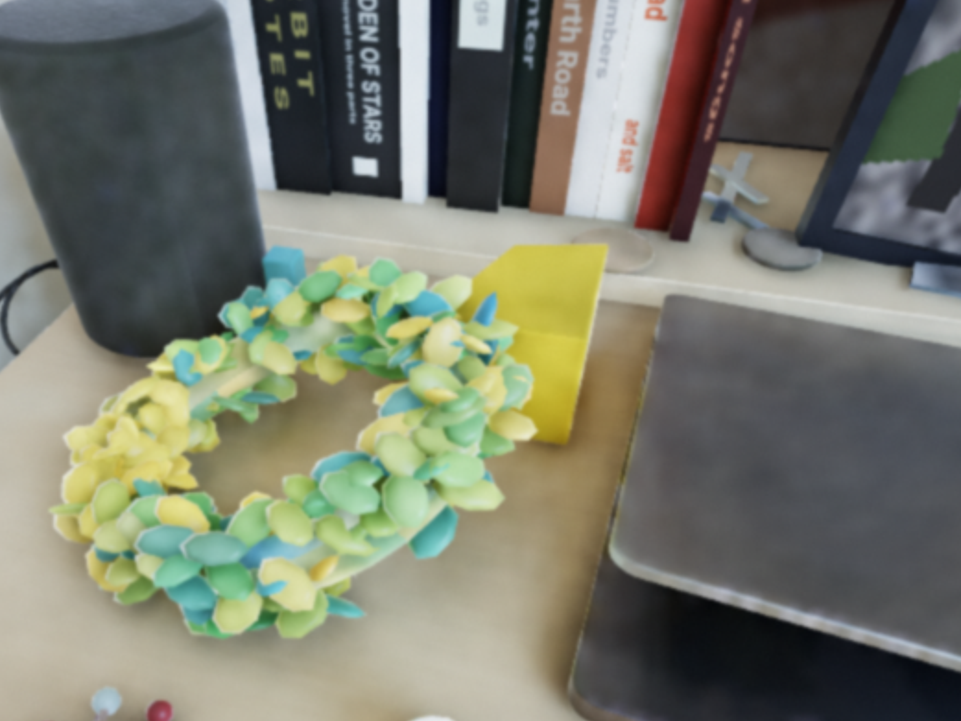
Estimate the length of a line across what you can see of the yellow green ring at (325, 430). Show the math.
Physical size ≈ 18.4 cm
Edge pixels: (118, 602), (494, 291)
Size in pixels = √((494 - 118)² + (602 - 291)²) = 488 px
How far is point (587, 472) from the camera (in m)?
0.330
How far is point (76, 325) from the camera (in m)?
0.414
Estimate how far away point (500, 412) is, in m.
0.267
